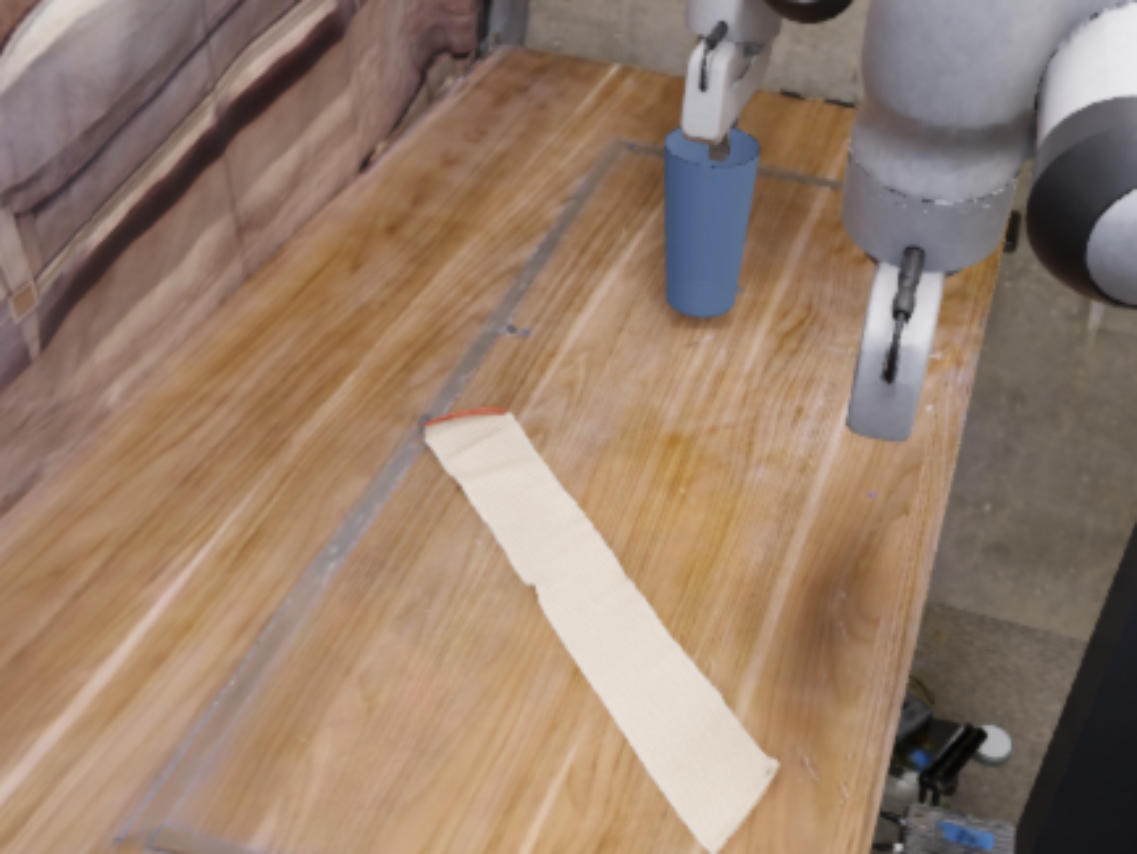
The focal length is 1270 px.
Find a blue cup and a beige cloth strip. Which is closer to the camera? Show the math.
Blue cup: at (694, 190), depth ≈ 116.5 cm
Beige cloth strip: at (670, 744), depth ≈ 90.4 cm
Comparison: 90.4 < 116.5
Answer: beige cloth strip
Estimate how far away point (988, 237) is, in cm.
64.6
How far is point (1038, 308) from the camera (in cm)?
181.1
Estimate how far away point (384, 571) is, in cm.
101.3
